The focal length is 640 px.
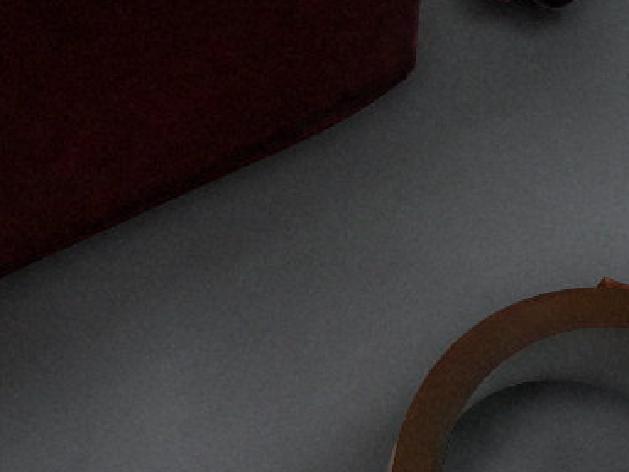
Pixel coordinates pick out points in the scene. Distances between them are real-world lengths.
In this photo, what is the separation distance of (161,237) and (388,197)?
0.07m

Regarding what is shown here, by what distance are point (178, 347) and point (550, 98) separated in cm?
14.5

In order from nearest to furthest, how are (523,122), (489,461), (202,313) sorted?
(489,461) → (202,313) → (523,122)

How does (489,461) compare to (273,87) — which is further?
(273,87)

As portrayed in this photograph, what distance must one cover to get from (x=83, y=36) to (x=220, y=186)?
7.3cm

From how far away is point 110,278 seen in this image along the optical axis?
189mm

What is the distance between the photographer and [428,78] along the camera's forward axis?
222 mm

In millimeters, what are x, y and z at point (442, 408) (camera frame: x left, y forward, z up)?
(-26, 128, -35)

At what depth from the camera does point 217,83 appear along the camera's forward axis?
17.2cm

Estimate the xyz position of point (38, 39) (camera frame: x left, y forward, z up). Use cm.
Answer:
(5.6, 13.2, 4.0)

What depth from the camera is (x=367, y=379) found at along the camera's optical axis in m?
0.17

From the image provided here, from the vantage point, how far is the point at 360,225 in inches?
7.66

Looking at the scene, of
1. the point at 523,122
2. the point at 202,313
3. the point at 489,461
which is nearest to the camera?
the point at 489,461

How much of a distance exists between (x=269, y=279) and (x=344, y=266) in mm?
22

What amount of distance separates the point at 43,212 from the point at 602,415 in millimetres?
159

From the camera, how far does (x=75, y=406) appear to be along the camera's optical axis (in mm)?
171

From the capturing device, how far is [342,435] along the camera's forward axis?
16.5 centimetres

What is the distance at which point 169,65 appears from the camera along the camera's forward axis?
6.22 inches

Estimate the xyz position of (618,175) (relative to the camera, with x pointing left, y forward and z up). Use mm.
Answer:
(-95, 200, 19)

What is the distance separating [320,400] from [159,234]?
2.79 inches

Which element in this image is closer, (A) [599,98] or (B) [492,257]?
(B) [492,257]

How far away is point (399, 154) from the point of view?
207 millimetres

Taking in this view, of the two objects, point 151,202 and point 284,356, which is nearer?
point 284,356
